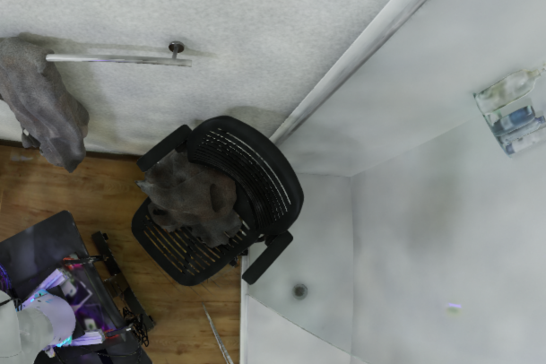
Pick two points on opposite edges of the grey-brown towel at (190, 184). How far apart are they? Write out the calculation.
True size ≈ 24.3 cm
Edge pixels: (172, 217), (201, 165)
Size in the image = √((201 − 172)² + (217 − 165)²) = 60 px
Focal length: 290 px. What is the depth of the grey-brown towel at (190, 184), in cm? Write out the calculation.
Depth = focal length × true size ÷ size in the image = 290 × 24.3 ÷ 60 = 117.5 cm
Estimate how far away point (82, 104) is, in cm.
94.7
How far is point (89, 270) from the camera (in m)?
0.75
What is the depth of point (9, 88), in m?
0.60
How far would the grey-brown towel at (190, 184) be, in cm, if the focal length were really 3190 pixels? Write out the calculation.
Depth = focal length × true size ÷ size in the image = 3190 × 24.3 ÷ 60 = 1292.0 cm
